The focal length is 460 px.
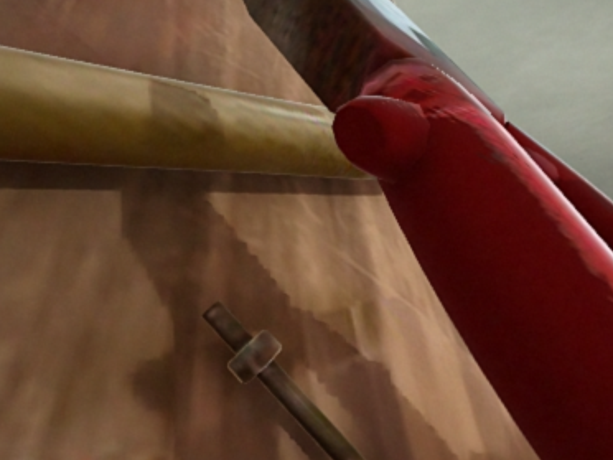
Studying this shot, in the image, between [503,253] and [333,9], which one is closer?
[503,253]

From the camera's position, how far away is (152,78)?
0.326ft

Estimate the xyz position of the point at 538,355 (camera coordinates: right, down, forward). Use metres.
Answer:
(0.017, 0.009, 0.034)

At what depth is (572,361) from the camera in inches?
1.28

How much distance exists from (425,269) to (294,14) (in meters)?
0.039

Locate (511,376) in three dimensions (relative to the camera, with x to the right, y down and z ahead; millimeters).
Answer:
(16, 12, 36)

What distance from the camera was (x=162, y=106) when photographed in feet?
0.311

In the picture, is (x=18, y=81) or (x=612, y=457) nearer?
(x=612, y=457)

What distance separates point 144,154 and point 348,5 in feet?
0.181

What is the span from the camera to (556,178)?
66mm

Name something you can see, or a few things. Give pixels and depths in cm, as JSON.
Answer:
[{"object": "long brass bolt", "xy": [318, 426], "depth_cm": 8.3}, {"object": "red handled pliers", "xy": [580, 305], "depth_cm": 3.4}]

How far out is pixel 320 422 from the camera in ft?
0.274

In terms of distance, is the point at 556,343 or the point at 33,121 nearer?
the point at 556,343

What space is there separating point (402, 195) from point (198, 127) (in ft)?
0.218

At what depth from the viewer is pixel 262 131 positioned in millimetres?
113

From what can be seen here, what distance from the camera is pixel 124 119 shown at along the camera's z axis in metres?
0.089

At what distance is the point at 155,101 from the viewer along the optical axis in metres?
0.094
